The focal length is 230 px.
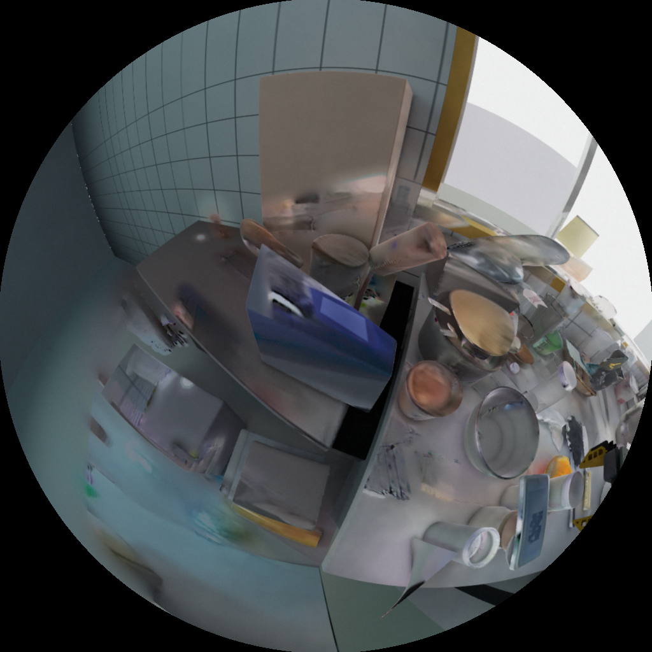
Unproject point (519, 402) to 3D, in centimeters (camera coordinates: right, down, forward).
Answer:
(41.8, 16.4, 34.0)

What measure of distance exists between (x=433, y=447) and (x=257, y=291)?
43.4 centimetres

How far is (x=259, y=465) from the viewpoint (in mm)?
632

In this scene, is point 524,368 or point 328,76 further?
point 524,368

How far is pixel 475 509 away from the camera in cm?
26.5

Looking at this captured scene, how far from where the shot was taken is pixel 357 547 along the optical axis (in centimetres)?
23.8

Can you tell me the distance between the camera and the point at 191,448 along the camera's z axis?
0.601m

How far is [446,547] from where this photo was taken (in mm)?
177

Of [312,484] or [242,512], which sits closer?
[312,484]

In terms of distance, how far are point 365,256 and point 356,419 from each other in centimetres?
34.9

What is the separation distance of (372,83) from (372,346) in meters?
0.485

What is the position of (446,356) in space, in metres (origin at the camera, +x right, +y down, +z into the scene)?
(0.220, 0.055, 0.371)

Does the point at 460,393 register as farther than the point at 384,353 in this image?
Yes

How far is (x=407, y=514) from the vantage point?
275 mm

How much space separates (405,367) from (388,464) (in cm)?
20.9

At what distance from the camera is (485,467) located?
0.862ft

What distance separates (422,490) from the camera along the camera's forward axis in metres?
0.302

